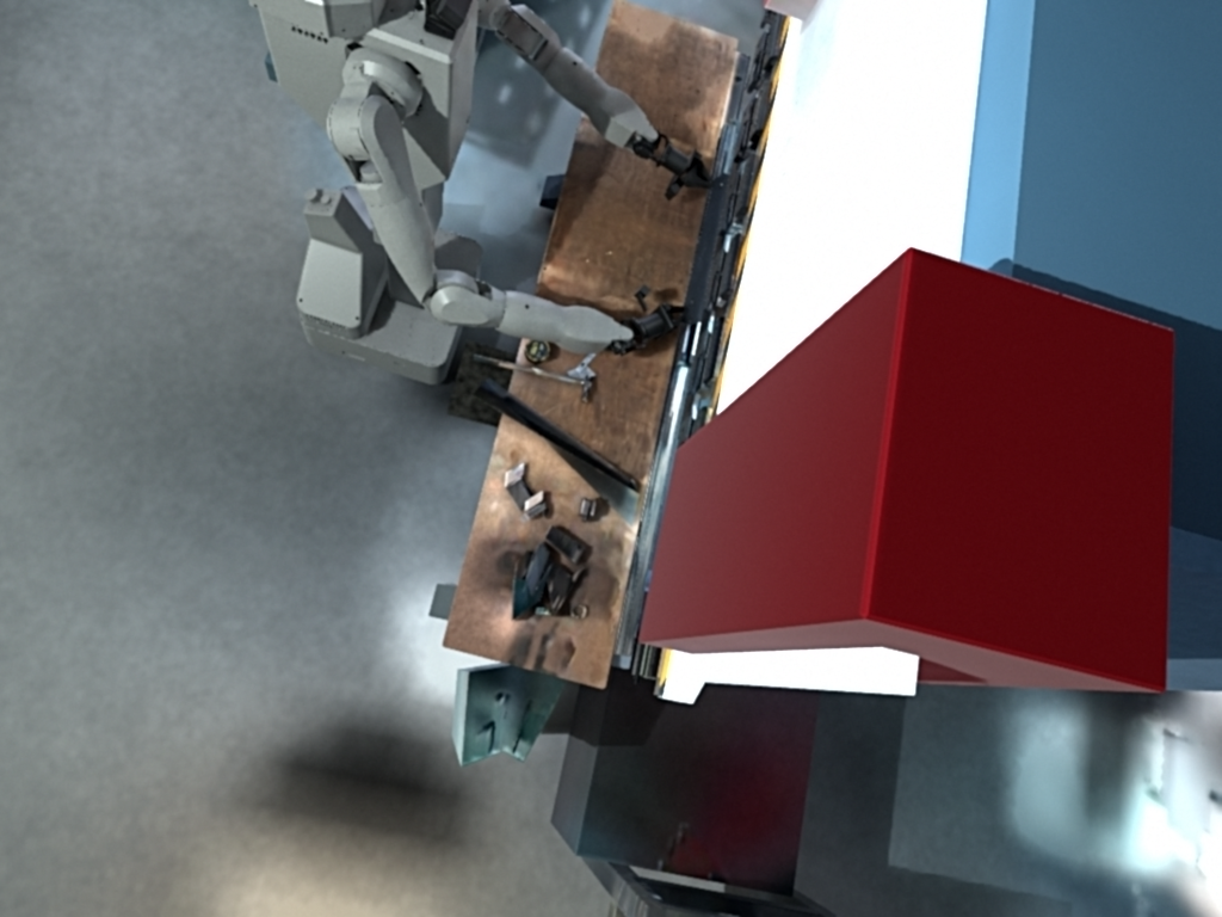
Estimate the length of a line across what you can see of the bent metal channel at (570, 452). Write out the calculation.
Real span ≈ 49.6 cm
Opposite edges: (484, 381), (636, 507)
Apparent span = √((636 − 484)² + (507 − 381)²) = 197 px
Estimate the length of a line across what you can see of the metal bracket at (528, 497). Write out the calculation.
Real span ≈ 12.8 cm
Opposite edges: (512, 469), (538, 514)
Apparent span = √((538 − 512)² + (514 − 469)²) = 52 px
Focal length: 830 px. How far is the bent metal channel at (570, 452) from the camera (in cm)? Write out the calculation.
Distance = focal length × real span ÷ apparent span = 830 × 49.6 ÷ 197 = 209.0 cm
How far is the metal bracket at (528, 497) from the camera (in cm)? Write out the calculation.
Distance = focal length × real span ÷ apparent span = 830 × 12.8 ÷ 52 = 204.3 cm
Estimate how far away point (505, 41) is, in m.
2.147
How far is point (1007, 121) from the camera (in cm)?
98.6
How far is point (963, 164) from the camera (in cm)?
104.4
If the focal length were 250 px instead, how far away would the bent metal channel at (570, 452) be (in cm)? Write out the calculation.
Distance = focal length × real span ÷ apparent span = 250 × 49.6 ÷ 197 = 62.9 cm
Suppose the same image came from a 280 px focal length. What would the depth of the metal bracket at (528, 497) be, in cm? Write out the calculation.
Distance = focal length × real span ÷ apparent span = 280 × 12.8 ÷ 52 = 68.9 cm
